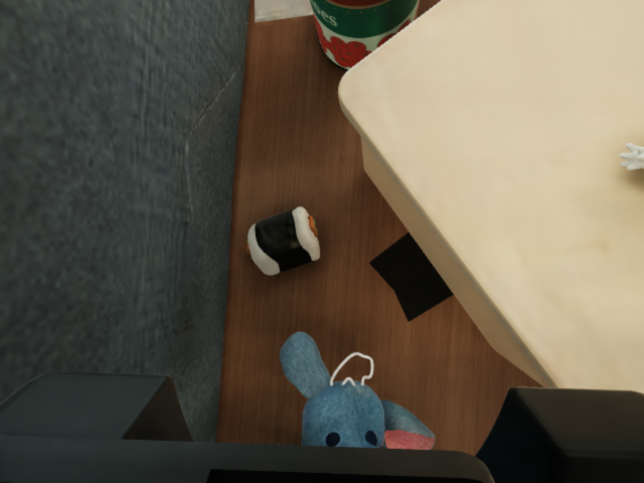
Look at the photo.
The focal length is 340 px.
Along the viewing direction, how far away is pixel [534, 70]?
11.0cm
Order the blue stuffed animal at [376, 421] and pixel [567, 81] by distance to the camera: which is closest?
Pixel [567, 81]
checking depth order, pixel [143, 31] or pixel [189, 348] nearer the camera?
Pixel [143, 31]
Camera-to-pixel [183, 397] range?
18.6cm
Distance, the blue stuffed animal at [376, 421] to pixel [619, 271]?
9.5cm
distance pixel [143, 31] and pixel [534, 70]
14.6cm
